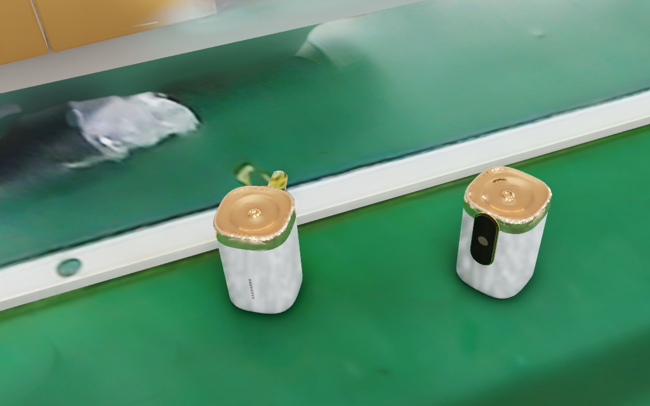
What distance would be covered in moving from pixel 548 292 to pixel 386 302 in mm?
112

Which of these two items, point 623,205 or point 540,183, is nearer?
point 540,183

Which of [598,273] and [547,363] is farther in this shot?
[598,273]

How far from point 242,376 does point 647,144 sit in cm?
39.7

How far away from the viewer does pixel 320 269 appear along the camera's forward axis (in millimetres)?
488

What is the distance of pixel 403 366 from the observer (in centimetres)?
42.4

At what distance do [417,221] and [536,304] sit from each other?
4.39 inches

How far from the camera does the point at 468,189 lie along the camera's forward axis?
1.417 ft

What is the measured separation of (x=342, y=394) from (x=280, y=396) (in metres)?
0.038

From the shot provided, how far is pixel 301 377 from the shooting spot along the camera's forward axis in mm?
421

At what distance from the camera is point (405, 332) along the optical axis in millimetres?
443

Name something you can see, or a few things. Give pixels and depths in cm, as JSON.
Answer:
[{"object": "white canister", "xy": [260, 251], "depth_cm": 41.6}]

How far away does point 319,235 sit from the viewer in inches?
20.24

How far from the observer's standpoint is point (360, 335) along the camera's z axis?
443 millimetres

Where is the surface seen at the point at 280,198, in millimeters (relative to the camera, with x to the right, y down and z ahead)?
(-29, -3, 437)

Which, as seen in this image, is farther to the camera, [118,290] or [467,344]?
[118,290]

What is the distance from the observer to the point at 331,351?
0.435m

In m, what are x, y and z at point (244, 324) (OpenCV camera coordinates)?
(-0.055, 0.083, 0.454)
